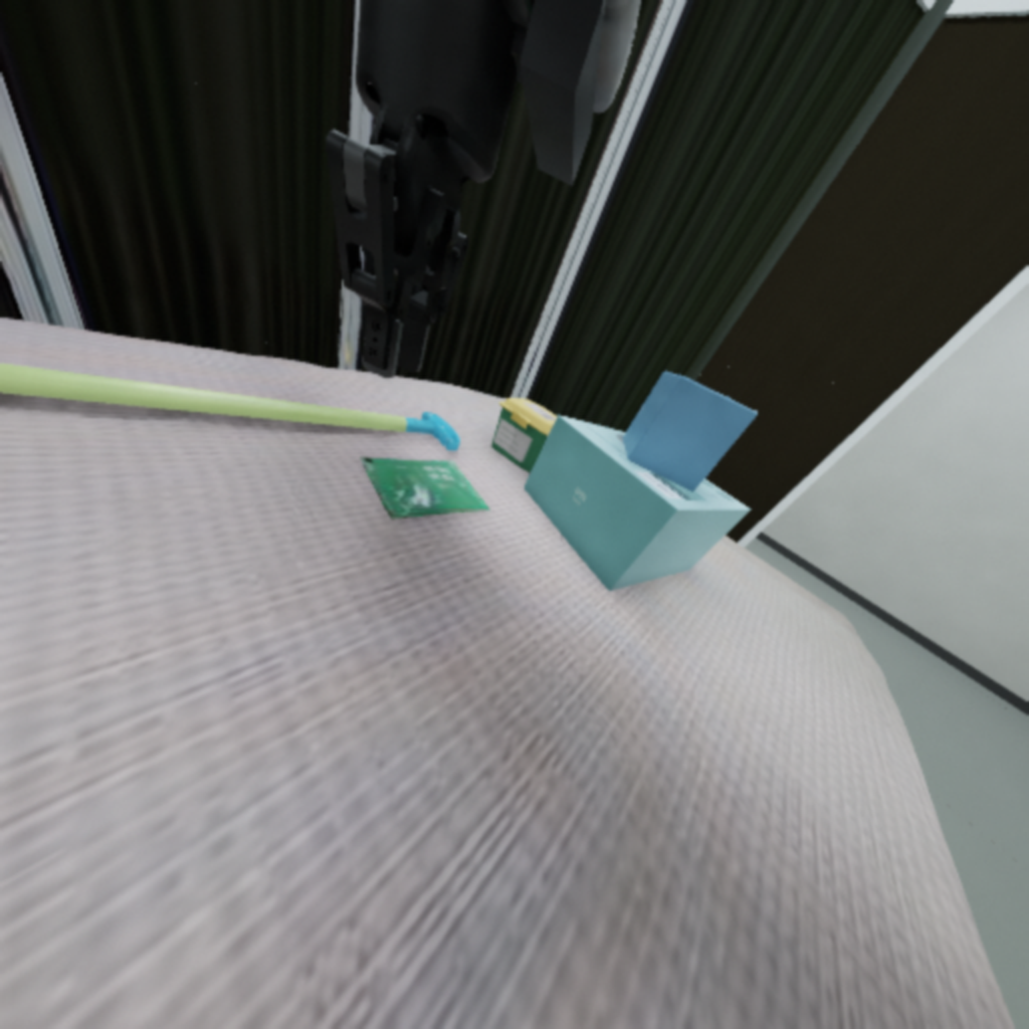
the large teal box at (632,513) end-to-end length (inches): 8.3
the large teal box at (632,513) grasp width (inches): 4.2
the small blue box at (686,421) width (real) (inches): 3.6
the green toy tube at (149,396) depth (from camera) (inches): 8.7
